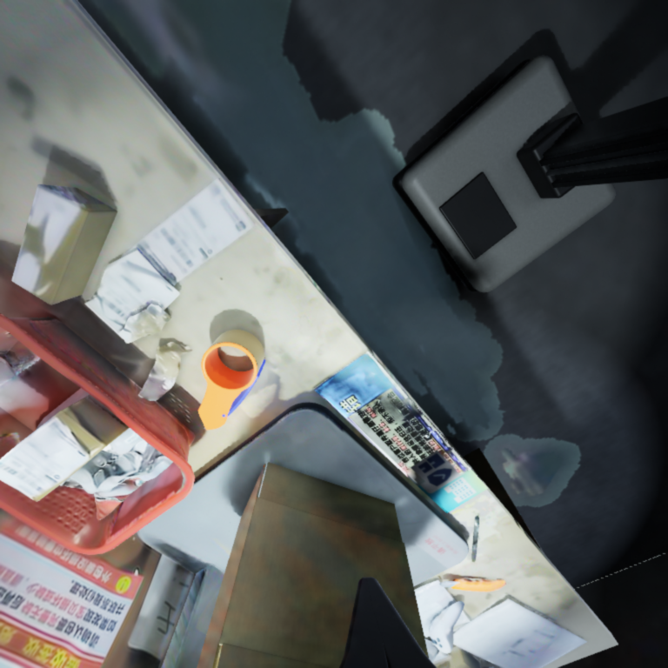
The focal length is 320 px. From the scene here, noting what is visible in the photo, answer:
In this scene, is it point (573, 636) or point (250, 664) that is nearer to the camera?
point (250, 664)

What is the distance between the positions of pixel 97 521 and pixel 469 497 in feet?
2.283

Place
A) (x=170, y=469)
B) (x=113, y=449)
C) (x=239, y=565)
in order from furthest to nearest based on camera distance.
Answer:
(x=170, y=469) > (x=113, y=449) > (x=239, y=565)

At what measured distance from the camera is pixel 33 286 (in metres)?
0.419

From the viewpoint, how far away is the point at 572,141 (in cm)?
74.3

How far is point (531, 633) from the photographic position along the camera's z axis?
2.606 ft

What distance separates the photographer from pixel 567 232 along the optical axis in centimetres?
98.3

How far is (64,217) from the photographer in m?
0.388

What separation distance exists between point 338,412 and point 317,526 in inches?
6.93

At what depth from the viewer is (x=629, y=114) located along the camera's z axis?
64.0 centimetres

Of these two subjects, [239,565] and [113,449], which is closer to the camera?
[239,565]

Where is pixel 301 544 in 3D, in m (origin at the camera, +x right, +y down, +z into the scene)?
(-0.047, 0.301, 0.459)

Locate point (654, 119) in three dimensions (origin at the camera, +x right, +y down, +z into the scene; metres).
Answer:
(0.552, -0.369, 0.554)

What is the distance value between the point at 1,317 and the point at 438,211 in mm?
974

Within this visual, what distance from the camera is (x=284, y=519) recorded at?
483 mm

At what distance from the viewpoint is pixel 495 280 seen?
103.2 centimetres

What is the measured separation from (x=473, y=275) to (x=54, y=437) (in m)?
1.069
